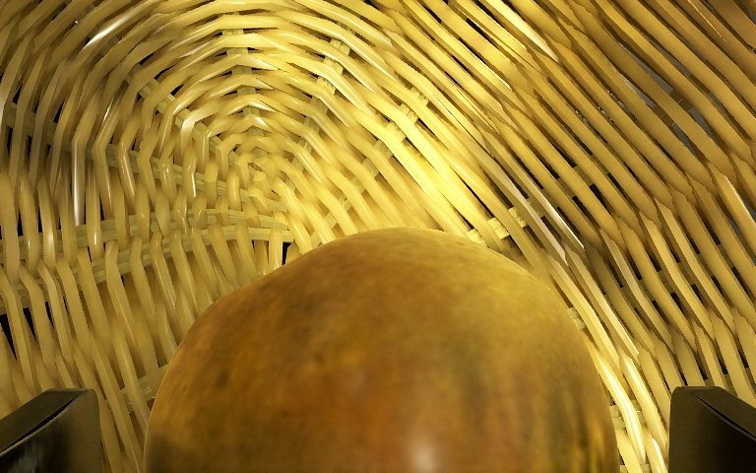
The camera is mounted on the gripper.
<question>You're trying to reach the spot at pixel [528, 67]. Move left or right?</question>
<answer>right</answer>
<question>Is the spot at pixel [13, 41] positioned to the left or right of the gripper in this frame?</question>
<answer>left</answer>
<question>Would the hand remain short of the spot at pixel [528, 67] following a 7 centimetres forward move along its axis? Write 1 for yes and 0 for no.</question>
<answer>0</answer>
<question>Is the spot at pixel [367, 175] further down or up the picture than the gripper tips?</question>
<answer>up</answer>
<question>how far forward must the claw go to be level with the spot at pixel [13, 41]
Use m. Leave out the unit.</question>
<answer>0.03</answer>
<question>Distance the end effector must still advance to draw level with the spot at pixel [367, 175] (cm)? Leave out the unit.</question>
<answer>4</answer>
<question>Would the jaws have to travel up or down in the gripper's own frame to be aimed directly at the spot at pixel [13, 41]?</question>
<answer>up</answer>
